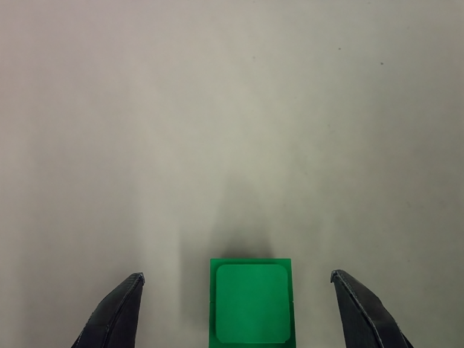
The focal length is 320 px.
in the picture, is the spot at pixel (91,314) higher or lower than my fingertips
lower
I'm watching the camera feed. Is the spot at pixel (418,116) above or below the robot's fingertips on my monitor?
above
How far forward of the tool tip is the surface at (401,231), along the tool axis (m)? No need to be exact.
0.05
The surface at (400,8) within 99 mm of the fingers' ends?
no
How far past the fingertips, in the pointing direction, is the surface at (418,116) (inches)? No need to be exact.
4
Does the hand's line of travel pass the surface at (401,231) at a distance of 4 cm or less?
no
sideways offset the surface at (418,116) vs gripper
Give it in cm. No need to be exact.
11 right
